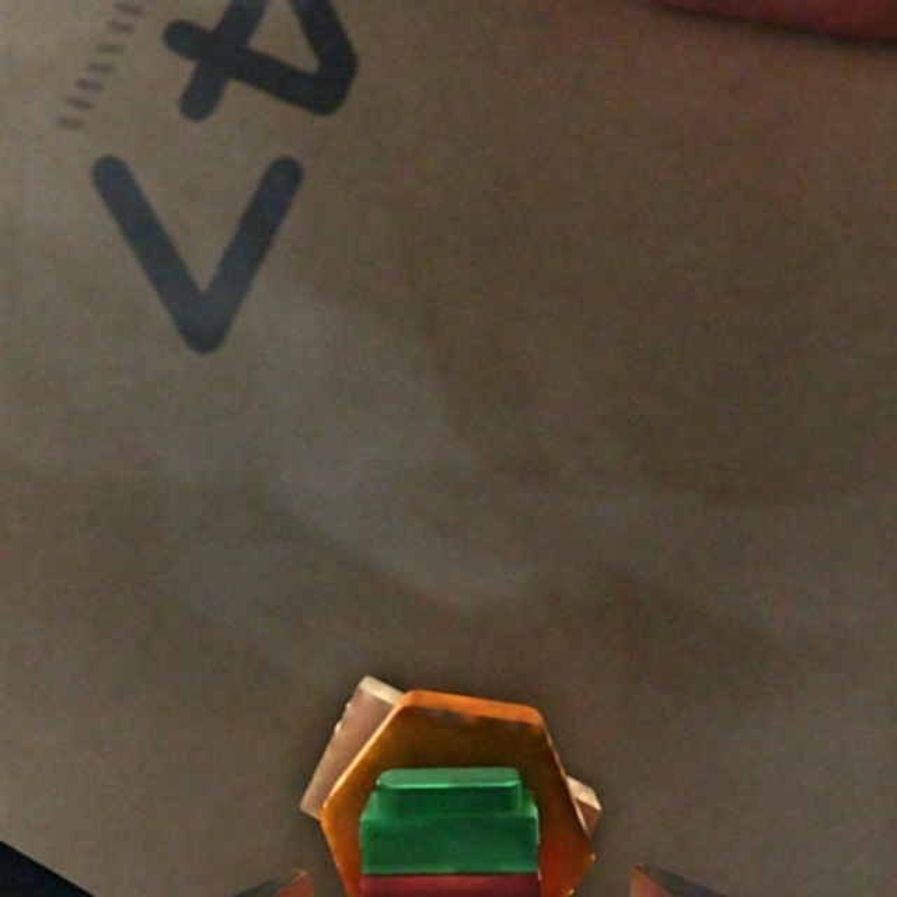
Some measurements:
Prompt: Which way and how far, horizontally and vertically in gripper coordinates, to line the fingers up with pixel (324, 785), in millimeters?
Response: 30 mm to the left, 13 mm down

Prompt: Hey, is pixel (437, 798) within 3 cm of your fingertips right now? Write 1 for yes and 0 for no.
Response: 1

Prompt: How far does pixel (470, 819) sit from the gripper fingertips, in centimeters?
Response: approx. 1.1 cm

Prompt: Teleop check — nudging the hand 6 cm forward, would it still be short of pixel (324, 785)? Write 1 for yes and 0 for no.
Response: 0

